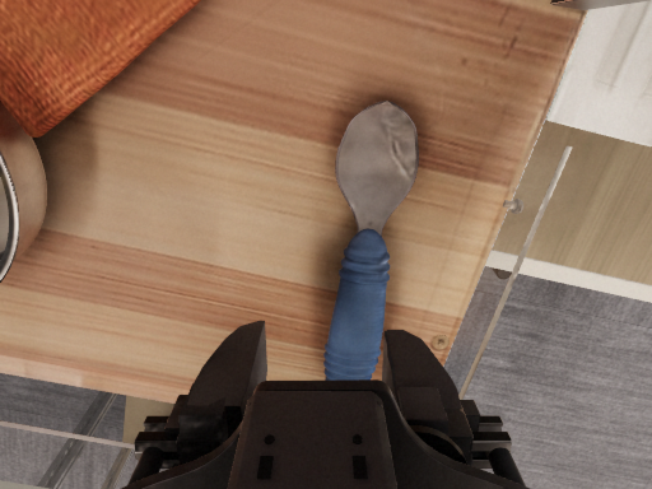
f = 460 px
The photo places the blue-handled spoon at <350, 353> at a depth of 19.0 cm.
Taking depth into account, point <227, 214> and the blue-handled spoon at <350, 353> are 7.5 cm apart.
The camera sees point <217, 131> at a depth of 17.1 cm.
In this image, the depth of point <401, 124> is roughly 16.1 cm.
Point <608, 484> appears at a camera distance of 106.8 cm.
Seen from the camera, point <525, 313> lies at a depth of 89.3 cm.
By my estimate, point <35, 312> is 20.1 cm from the camera.
